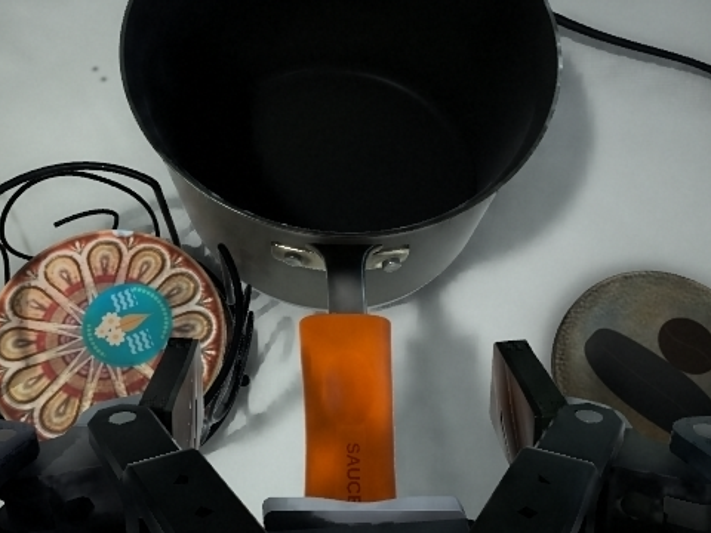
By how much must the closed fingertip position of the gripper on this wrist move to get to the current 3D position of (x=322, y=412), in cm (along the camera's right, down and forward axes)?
(-0.7, 1.7, 2.7)

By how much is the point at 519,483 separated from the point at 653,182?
1.116ft

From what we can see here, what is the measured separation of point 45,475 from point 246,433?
0.23m

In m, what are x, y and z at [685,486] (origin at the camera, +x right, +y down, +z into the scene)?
(0.055, 0.037, 0.134)

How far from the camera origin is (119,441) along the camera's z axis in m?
0.13

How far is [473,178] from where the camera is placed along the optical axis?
0.41m

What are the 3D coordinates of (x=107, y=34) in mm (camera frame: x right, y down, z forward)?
(-139, -130, 438)

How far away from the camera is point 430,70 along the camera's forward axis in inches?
16.13

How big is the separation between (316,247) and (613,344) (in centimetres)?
16.6

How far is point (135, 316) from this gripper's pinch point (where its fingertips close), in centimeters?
17.6

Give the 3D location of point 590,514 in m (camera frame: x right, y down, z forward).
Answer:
(0.035, 0.037, 0.120)

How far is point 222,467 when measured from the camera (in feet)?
1.14

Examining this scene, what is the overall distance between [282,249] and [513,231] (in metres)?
0.15

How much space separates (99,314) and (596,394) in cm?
22.4

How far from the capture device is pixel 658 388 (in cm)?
36.5

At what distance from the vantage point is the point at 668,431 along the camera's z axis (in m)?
0.36

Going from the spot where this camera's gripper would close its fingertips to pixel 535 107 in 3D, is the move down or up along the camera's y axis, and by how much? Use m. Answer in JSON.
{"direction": "up", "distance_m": 0.086}

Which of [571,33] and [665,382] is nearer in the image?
[665,382]

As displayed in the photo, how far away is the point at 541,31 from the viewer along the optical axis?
0.32 m

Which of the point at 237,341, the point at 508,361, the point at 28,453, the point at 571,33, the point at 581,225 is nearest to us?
the point at 28,453

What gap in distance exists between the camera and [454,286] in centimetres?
38.8

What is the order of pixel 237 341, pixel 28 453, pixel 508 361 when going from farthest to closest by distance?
pixel 237 341 > pixel 508 361 > pixel 28 453

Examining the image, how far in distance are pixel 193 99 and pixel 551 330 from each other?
0.676 feet

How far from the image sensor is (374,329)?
24.4cm

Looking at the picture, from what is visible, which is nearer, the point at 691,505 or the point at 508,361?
the point at 691,505

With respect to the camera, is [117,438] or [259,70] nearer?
[117,438]

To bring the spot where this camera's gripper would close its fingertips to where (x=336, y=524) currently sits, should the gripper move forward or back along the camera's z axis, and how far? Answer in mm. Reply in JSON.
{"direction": "back", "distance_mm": 75}
